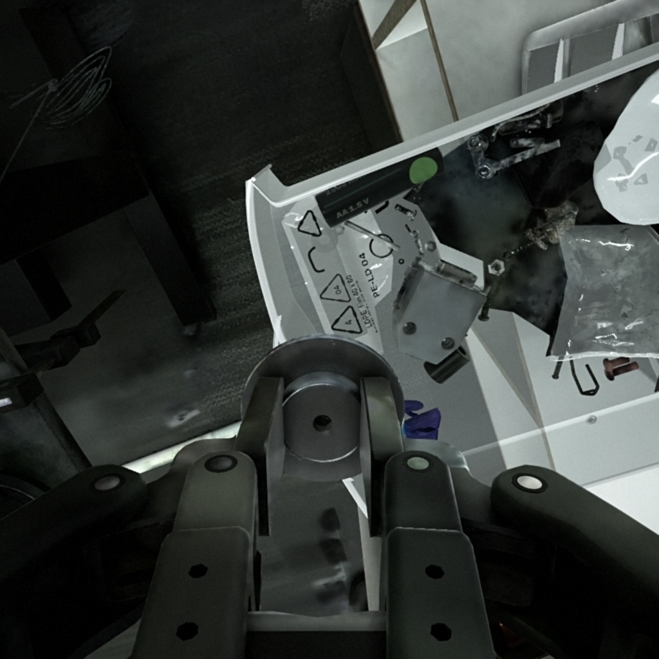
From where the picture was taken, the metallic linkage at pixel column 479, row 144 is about 20 centimetres away.
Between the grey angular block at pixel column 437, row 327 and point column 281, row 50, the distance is 95 centimetres.
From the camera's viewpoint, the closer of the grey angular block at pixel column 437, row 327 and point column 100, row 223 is the grey angular block at pixel column 437, row 327.
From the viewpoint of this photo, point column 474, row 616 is 6 centimetres away.
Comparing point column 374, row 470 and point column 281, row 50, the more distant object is point column 281, row 50.
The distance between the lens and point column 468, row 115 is 32 centimetres.
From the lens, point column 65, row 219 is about 72 centimetres away.
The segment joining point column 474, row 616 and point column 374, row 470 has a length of 5 centimetres.
